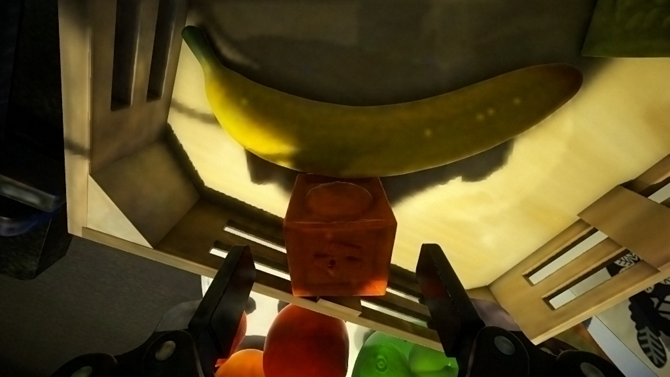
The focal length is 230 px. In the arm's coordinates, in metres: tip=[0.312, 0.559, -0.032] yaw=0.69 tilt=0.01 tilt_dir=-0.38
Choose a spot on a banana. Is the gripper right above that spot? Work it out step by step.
Banana: pixel (267, 122)
Where the gripper would land: (334, 195)
Offset right in the picture ≈ -0.030 m
Offset up in the picture ≈ 0.058 m
Picture right, in the arm's axes = (cos(yaw), sin(yaw)) = (cos(0.69), sin(0.69)) = (0.771, 0.637)
Picture up, in the arm's axes = (-sin(yaw), cos(yaw)) = (-0.637, 0.771)
Move = offset right · picture right + offset up · picture up = -0.030 · (0.771, 0.637) + 0.058 · (-0.637, 0.771) = (-0.060, 0.026) m
Target = tip + move = (0.312, 0.559) + (-0.060, 0.026) = (0.252, 0.585) m
Distance to move = √((-0.060)² + 0.026²) = 0.065 m
Lined up (within 0.02 m)? 0.065 ≥ 0.02, so no
